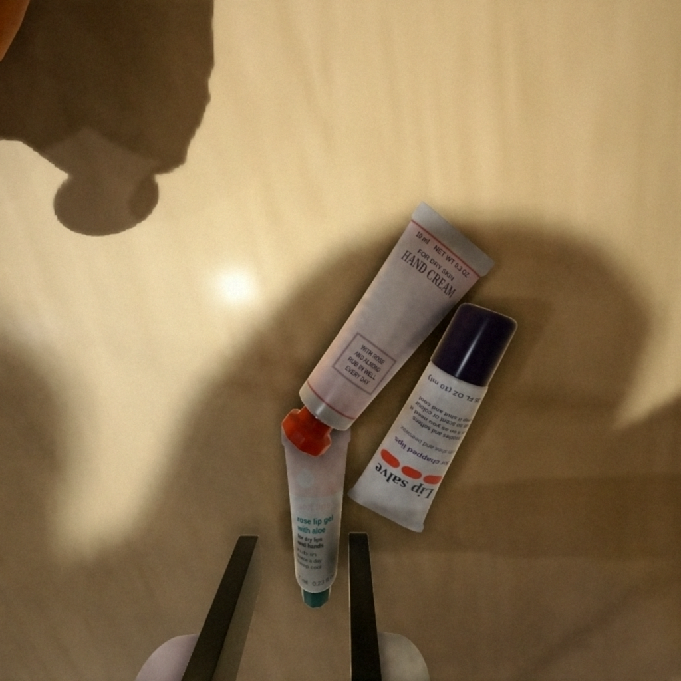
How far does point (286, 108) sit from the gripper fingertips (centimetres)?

Around 15.1 cm

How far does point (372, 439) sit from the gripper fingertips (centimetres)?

Around 5.1 cm

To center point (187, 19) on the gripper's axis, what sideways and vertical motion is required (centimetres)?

2.9 cm to the left, 17.2 cm up

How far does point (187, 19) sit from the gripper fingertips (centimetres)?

Around 17.5 cm

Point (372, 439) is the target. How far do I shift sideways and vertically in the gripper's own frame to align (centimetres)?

2.6 cm to the right, 4.3 cm up

